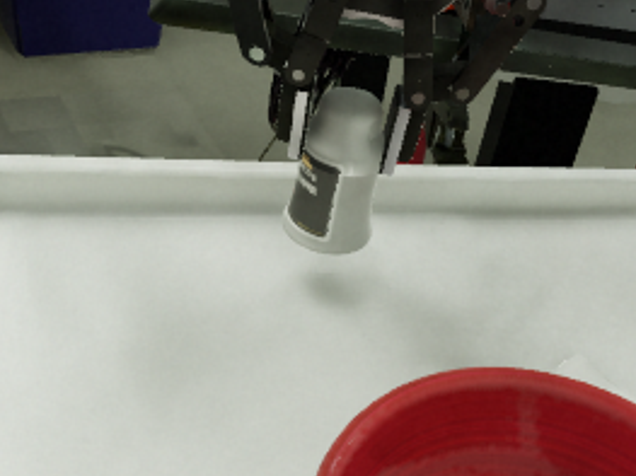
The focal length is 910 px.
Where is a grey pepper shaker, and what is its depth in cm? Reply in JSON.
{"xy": [347, 172], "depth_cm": 40.0}
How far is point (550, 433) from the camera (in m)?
0.35
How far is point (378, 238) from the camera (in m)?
0.50
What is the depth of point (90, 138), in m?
1.85
